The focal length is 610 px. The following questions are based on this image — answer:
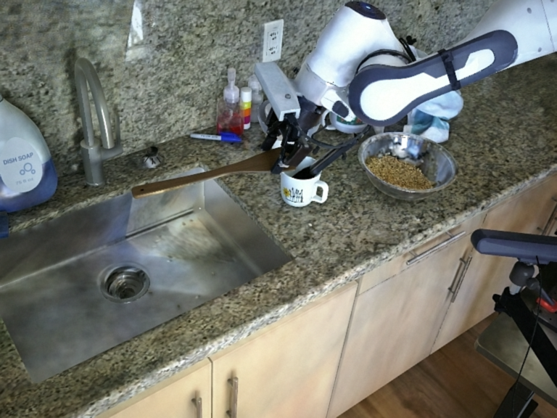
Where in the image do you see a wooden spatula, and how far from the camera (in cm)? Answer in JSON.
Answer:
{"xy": [257, 166], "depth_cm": 119.1}

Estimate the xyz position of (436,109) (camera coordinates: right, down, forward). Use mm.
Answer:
(434, -274, 1680)

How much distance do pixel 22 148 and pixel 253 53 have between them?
63.0cm

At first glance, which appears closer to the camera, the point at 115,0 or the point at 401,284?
the point at 115,0

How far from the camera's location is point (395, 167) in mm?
1542

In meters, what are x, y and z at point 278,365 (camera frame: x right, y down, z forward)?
(-0.001, 0.356, 1.394)

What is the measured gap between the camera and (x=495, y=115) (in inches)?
70.85

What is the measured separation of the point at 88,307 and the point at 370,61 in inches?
32.79

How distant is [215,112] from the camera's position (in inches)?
63.90

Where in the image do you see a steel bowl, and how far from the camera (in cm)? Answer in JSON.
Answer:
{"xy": [403, 146], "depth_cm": 157.2}

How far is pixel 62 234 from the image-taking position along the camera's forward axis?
1411mm

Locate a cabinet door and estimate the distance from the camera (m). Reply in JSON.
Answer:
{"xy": [375, 357], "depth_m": 1.739}

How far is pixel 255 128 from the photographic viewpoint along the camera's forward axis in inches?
65.26

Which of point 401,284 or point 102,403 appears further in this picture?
point 401,284

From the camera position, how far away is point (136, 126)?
4.906 feet

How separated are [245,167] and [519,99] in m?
1.094

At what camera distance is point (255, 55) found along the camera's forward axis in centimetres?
159.2

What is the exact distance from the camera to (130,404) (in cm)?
112.9

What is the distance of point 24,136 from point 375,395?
140.3 centimetres

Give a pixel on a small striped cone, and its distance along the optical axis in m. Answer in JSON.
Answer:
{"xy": [158, 159], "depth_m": 1.502}

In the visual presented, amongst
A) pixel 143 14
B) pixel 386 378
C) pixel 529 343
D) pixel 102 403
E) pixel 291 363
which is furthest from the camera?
pixel 386 378
